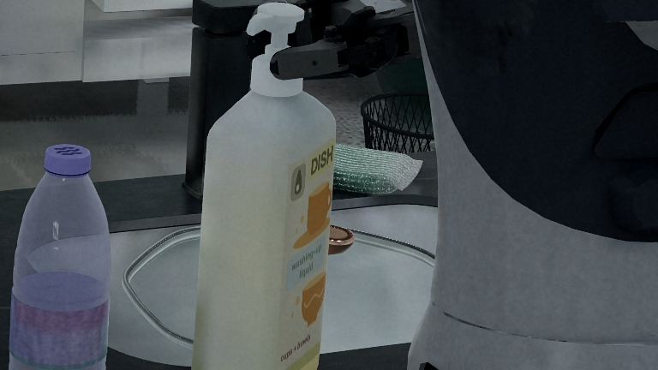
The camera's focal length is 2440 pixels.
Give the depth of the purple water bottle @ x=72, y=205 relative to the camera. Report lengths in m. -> 1.76
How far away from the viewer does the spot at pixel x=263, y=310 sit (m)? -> 1.79
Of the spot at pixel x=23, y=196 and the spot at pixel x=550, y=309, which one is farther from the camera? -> spot at pixel x=23, y=196
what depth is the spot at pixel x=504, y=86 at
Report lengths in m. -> 1.52
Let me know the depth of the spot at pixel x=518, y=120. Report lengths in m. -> 1.53
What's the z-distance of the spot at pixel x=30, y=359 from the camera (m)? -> 1.79
